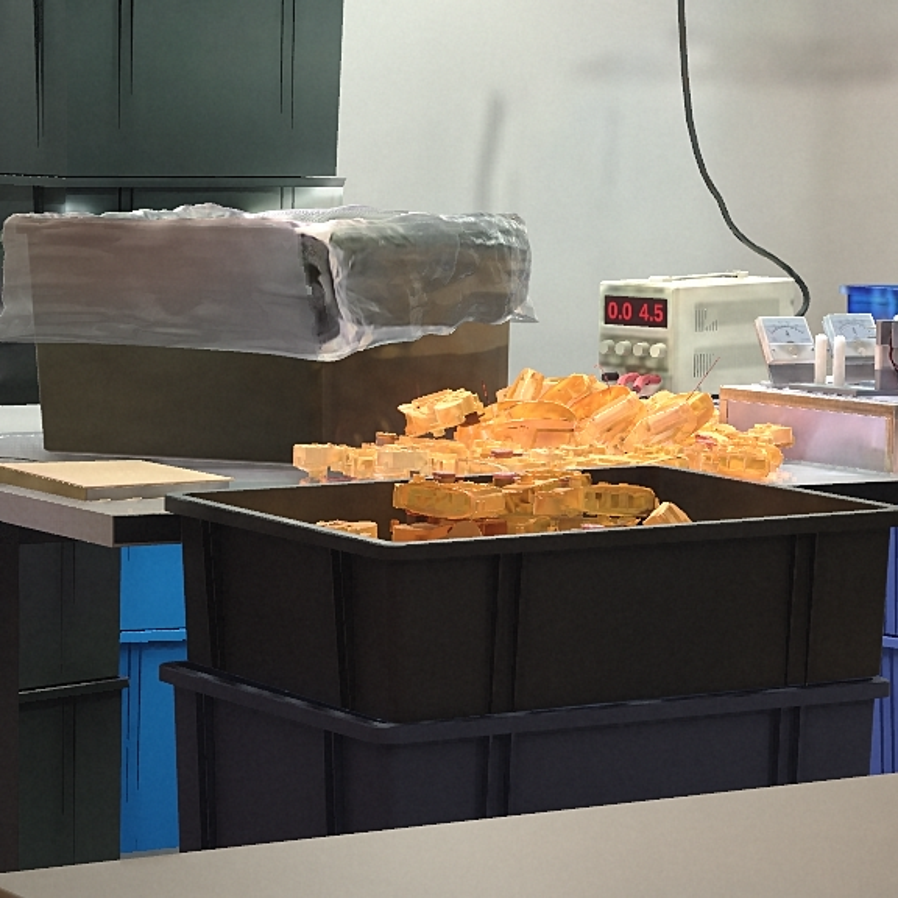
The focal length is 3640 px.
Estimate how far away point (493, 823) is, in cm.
189.6
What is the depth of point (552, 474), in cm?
334.3
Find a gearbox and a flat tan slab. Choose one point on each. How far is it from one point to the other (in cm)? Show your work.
Gearbox: pixel (451, 502), depth ≈ 330.1 cm
Flat tan slab: pixel (136, 471), depth ≈ 345.9 cm
Gap across the image ≈ 30.7 cm
Depth gap = 345.9 - 330.1 = 15.8 cm
Distance = √(gap across the image² + depth gap²) = √(30.7² + 15.8²) = 34.5 cm
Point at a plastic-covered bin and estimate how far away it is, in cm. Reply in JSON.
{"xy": [156, 292], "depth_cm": 368.7}
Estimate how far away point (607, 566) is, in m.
3.027
